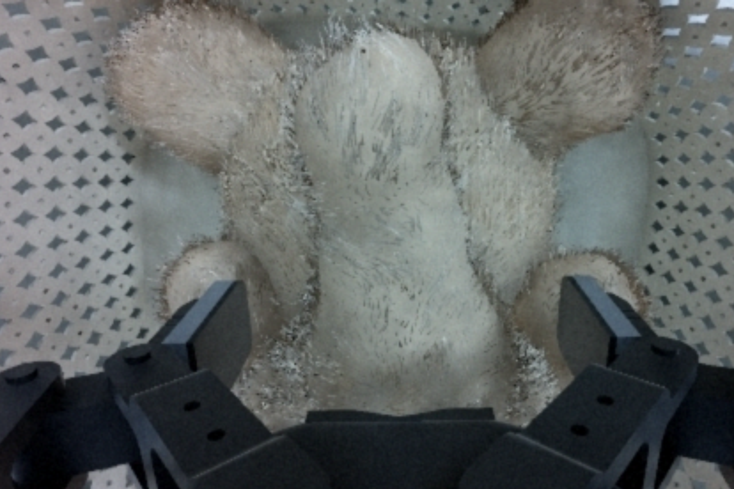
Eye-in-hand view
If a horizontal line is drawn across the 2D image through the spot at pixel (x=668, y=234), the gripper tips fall below it.
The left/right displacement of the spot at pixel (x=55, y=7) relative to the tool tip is 11 cm left.
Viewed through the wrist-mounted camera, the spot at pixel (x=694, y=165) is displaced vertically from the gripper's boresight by 2 cm up.
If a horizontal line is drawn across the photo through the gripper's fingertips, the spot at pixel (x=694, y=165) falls above it.
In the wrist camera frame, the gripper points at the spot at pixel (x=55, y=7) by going up.
